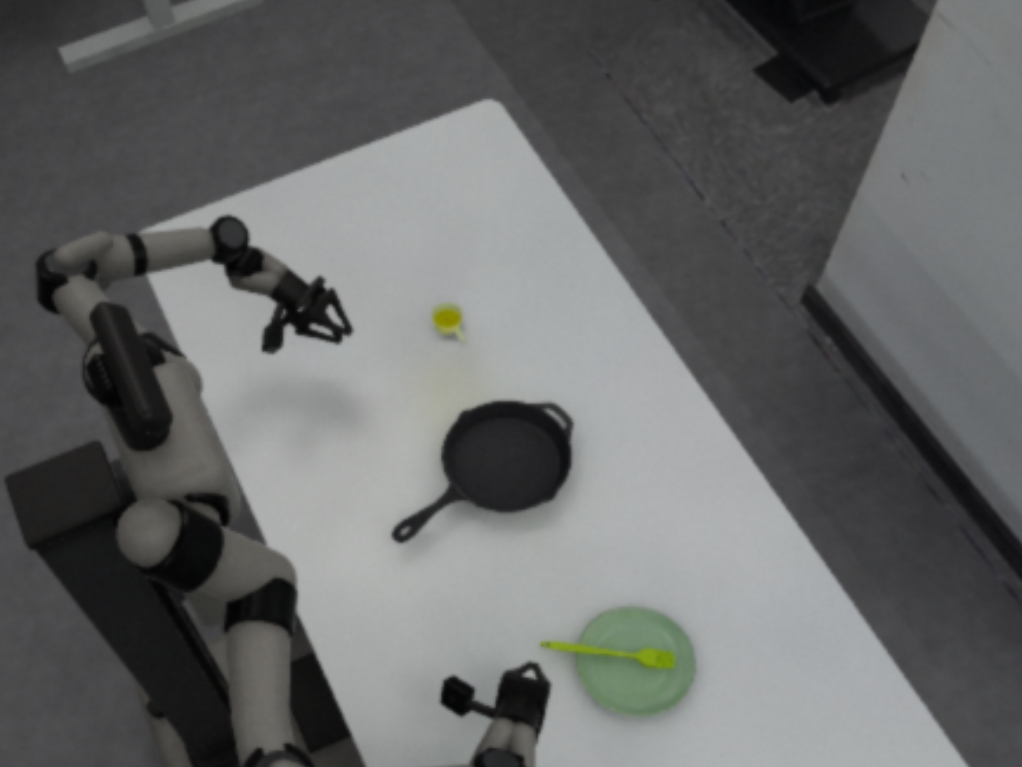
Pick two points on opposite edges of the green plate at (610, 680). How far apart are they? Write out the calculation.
Actual size: about 17.5 cm
Edges: (636, 607), (636, 715)
Size in the image = 715 - 607 = 108 px
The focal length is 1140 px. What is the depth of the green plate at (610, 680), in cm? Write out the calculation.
Depth = focal length * actual size / size in the image = 1140 * 17.5 / 108 = 184.7 cm
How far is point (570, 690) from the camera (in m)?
1.759
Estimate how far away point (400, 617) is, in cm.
183.4
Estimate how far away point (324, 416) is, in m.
2.016
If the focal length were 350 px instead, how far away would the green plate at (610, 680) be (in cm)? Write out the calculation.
Depth = focal length * actual size / size in the image = 350 * 17.5 / 108 = 56.7 cm
